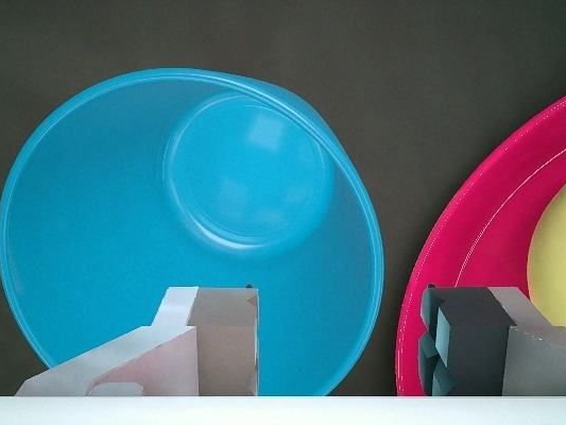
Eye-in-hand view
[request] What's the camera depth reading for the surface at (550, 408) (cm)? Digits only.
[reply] 5.5
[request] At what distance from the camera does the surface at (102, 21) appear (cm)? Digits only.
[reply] 19.8
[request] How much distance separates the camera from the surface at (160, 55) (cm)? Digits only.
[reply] 19.9
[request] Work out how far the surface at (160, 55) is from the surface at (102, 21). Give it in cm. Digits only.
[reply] 2.1
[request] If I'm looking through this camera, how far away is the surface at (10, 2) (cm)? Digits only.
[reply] 20.0
